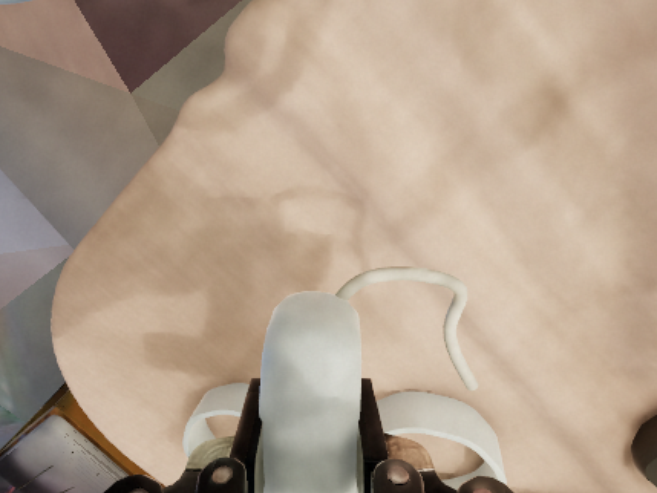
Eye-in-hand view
Q1. Guess how far the surface at (591, 6) is from the lens. A rough figure will do. Spell it out.
A1. six inches

Q2. Guess how far the surface at (550, 476) is from the lens. A rough figure will do. Spell it out.
A2. eleven inches

Q3. Guess how far the surface at (362, 37) is from the lens. A rough figure will do. Spell it out.
A3. seven inches

Q4. Guess how far the surface at (267, 92) is from the lens. A rough figure will do. Spell it out.
A4. seven inches

Q5. Guess how far the surface at (227, 357) is from the lens. A rough figure will do. Spell it out.
A5. eleven inches

